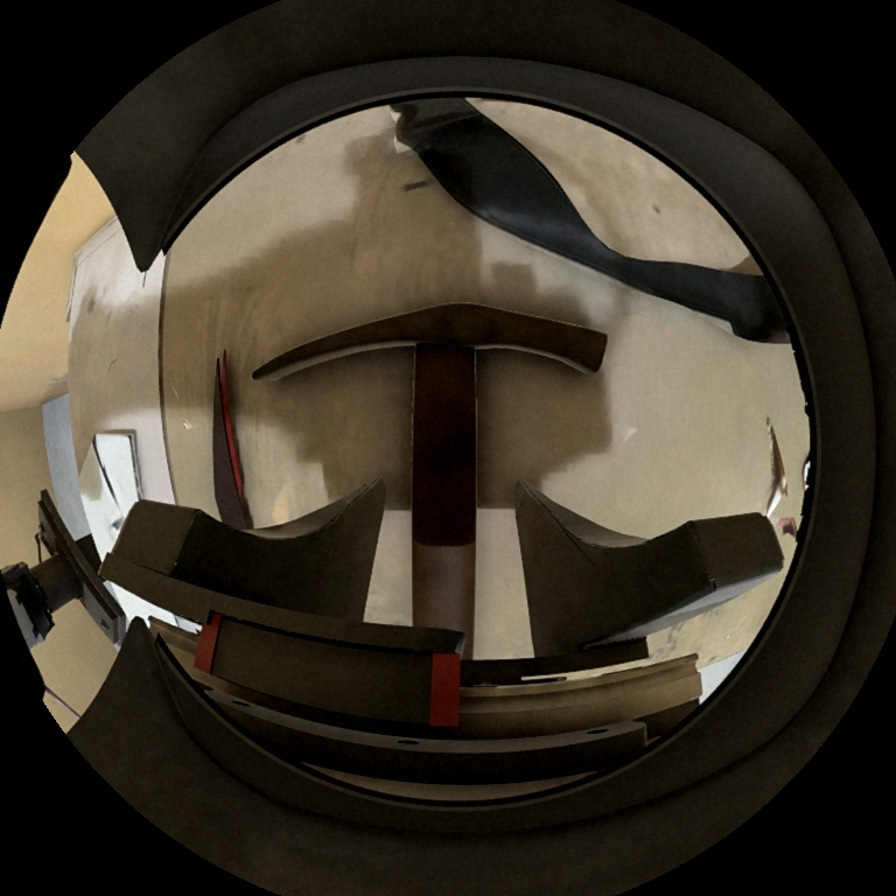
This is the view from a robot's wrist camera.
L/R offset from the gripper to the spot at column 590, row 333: right by 62 millimeters
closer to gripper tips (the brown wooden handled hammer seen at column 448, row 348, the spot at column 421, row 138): the brown wooden handled hammer seen at column 448, row 348
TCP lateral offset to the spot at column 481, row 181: right by 14 millimeters
